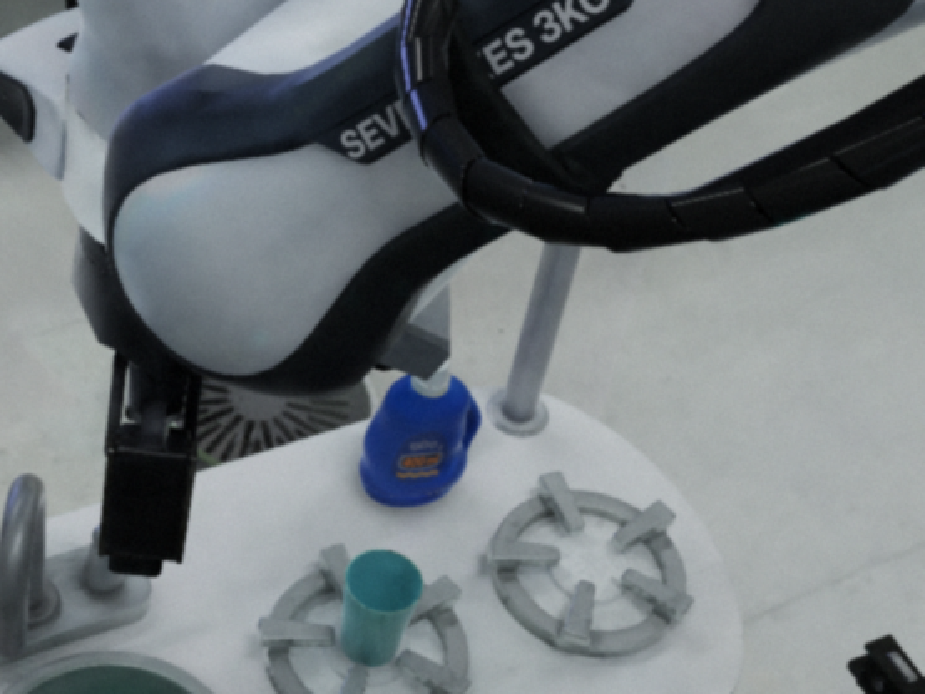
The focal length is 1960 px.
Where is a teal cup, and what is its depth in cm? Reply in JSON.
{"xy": [377, 597], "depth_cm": 124.3}
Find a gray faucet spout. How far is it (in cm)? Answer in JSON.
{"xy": [20, 524], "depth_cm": 109.2}
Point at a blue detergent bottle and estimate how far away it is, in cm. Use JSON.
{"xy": [430, 462], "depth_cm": 130.6}
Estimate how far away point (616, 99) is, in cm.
45.1
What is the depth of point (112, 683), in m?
1.237
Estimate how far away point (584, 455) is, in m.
1.391
